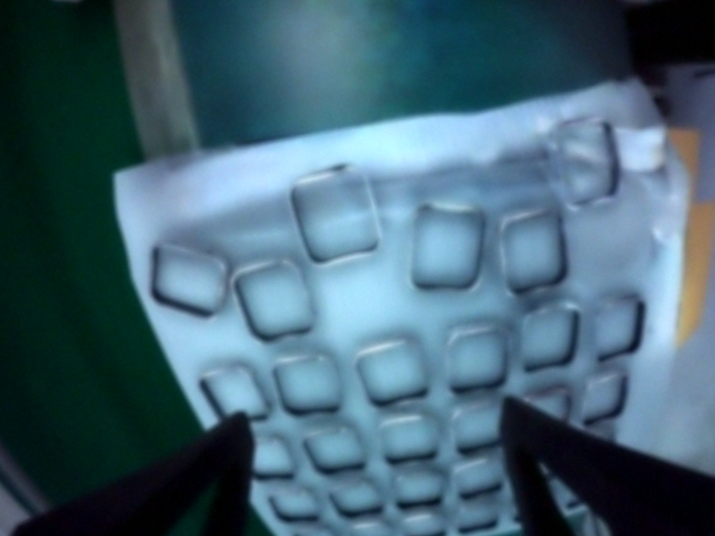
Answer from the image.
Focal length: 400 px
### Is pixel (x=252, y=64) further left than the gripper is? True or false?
true

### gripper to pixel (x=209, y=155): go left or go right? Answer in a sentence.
Aligning the TCP with pixel (x=209, y=155) requires a shift to the left.

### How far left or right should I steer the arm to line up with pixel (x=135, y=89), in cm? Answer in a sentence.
Compared with the fingertips, pixel (x=135, y=89) sits off to the side by 13.9 centimeters left.

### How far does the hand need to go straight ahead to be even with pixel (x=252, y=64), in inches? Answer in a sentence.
For the fingertips to be even with pixel (x=252, y=64), the arm must advance 5.2 inches.

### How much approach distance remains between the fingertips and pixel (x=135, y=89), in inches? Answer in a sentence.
The forward distance from the fingertips along the tool axis to pixel (x=135, y=89) is 5.2 inches.

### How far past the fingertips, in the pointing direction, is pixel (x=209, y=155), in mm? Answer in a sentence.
Measured along the approach axis, the fingertips are short of pixel (x=209, y=155) by 113 millimeters.

